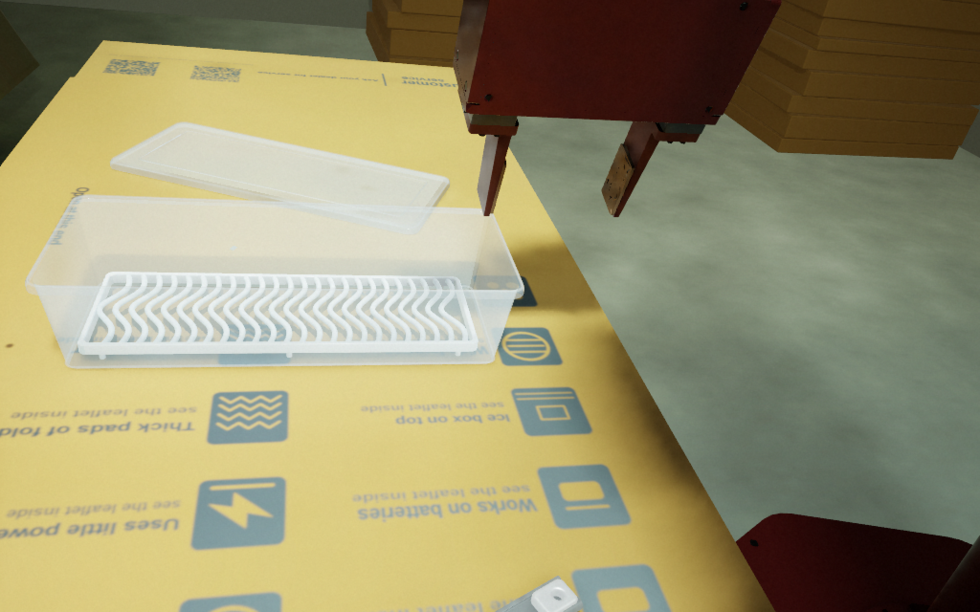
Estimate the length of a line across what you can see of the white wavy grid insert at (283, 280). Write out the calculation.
Actual size ≈ 24.7 cm
Opposite edges: (104, 278), (460, 283)
Size in pixels = √((460 - 104)² + (283 - 278)²) = 356 px
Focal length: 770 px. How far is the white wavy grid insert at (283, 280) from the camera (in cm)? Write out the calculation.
Distance = focal length × actual size / size in pixels = 770 × 24.7 / 356 = 53.4 cm
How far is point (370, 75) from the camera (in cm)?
102.2
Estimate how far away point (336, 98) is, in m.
0.928
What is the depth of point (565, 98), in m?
0.384
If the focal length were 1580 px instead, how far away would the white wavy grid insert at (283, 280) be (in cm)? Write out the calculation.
Distance = focal length × actual size / size in pixels = 1580 × 24.7 / 356 = 109.6 cm
